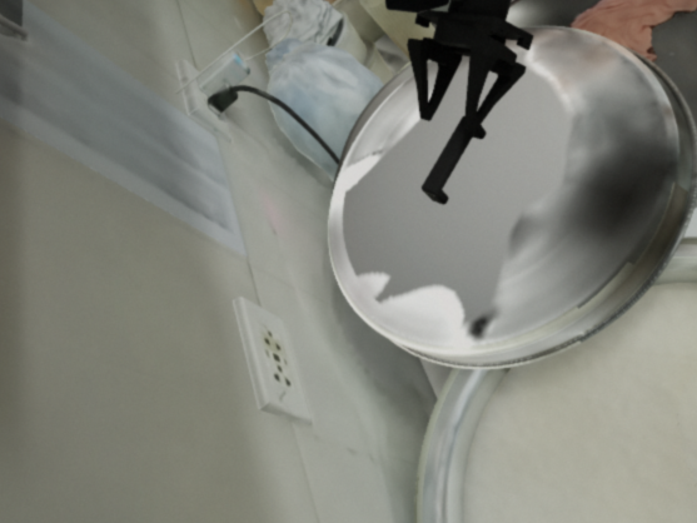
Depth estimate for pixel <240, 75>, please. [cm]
88.0 centimeters
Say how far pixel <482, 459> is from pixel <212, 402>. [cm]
28.0 centimeters
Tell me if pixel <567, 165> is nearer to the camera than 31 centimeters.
no
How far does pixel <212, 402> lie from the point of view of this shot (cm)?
51.9 centimeters
